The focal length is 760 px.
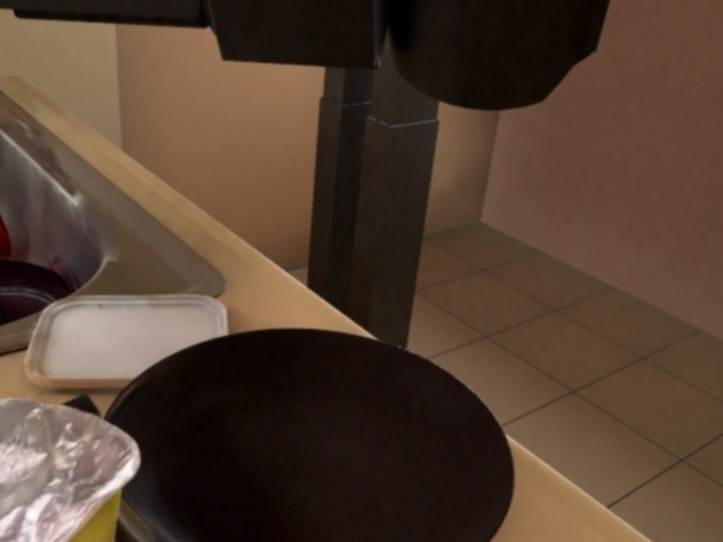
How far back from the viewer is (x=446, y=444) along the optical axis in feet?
1.314

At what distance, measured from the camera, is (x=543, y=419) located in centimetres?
194.0

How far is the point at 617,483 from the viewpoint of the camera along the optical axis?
1.753 metres

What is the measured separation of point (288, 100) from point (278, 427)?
1.963 meters

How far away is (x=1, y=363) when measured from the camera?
17.31 inches

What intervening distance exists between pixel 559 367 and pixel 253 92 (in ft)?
3.858

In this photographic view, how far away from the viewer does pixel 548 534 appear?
14.32 inches

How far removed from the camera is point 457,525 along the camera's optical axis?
346mm

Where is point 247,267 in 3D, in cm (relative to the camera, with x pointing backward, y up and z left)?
(-58.2, 0.3, 8.8)

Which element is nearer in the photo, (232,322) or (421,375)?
(421,375)

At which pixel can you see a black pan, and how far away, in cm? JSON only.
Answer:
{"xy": [336, 486], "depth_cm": 37.4}

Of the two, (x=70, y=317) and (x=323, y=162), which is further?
(x=323, y=162)

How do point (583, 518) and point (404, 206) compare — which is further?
point (404, 206)

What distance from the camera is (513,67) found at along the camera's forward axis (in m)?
0.339

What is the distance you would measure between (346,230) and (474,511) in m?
0.691

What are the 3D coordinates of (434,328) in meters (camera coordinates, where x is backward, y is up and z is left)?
(-2.297, -0.173, -0.218)

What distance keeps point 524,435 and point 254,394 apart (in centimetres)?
155.3

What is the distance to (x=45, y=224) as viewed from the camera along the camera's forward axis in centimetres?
75.3
